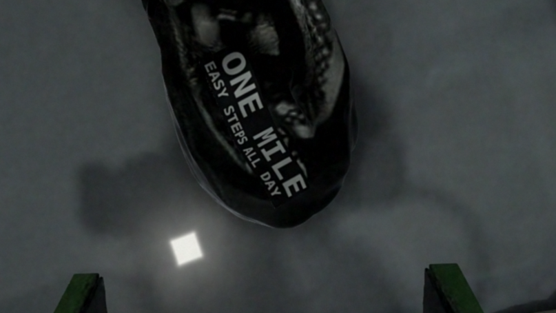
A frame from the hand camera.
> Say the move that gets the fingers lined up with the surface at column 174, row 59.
Move 36 millimeters to the left and 48 millimeters up.
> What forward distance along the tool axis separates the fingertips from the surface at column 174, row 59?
Close to 70 millimeters.
